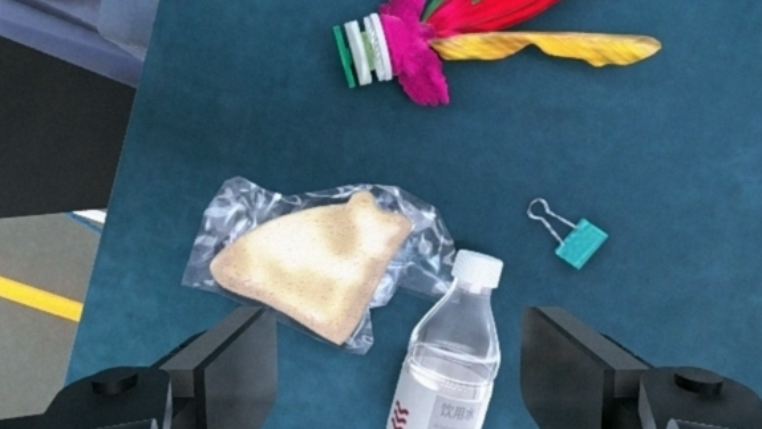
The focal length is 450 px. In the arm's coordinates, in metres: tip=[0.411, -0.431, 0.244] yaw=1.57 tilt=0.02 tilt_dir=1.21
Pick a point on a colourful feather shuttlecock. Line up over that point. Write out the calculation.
Colourful feather shuttlecock: pixel (453, 12)
Where the gripper would land: (386, 237)
Error right in the image: about 0.043 m
Error up in the image: about 0.147 m
Image right, in the arm's axes = (cos(yaw), sin(yaw)) = (cos(1.57), sin(1.57)) = (0.001, 1.000)
Image up, in the arm's axes = (-sin(yaw), cos(yaw)) = (-1.000, 0.001)
Move = error right * image right + error up * image up = 0.043 * (0.001, 1.000) + 0.147 * (-1.000, 0.001) = (-0.147, 0.043) m
Goal = tip + move = (0.411, -0.431) + (-0.147, 0.043) = (0.264, -0.388) m
Length of the move = sqrt((-0.147)^2 + 0.043^2) = 0.153 m
Already lined up (within 0.02 m)? 0.153 >= 0.02, so no
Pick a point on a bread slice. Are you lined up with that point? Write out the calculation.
Bread slice: pixel (332, 251)
Where the gripper would land: (386, 237)
Error right in the image: about -0.038 m
Error up in the image: about -0.010 m
Image right, in the arm's axes = (cos(yaw), sin(yaw)) = (cos(1.57), sin(1.57)) = (0.001, 1.000)
Image up, in the arm's axes = (-sin(yaw), cos(yaw)) = (-1.000, 0.001)
Move = error right * image right + error up * image up = -0.038 * (0.001, 1.000) + (-0.010) * (-1.000, 0.001) = (0.010, -0.038) m
Goal = tip + move = (0.411, -0.431) + (0.010, -0.038) = (0.421, -0.469) m
Length of the move = sqrt(0.010^2 + (-0.038)^2) = 0.039 m
Lined up (within 0.02 m)? 0.039 >= 0.02, so no
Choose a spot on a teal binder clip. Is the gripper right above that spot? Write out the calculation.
Teal binder clip: pixel (575, 249)
Where the gripper would land: (386, 237)
Error right in the image: about 0.137 m
Error up in the image: about -0.011 m
Image right, in the arm's axes = (cos(yaw), sin(yaw)) = (cos(1.57), sin(1.57)) = (0.001, 1.000)
Image up, in the arm's axes = (-sin(yaw), cos(yaw)) = (-1.000, 0.001)
Move = error right * image right + error up * image up = 0.137 * (0.001, 1.000) + (-0.011) * (-1.000, 0.001) = (0.011, 0.137) m
Goal = tip + move = (0.411, -0.431) + (0.011, 0.137) = (0.422, -0.294) m
Length of the move = sqrt(0.011^2 + 0.137^2) = 0.137 m
Lined up (within 0.02 m)? 0.137 >= 0.02, so no
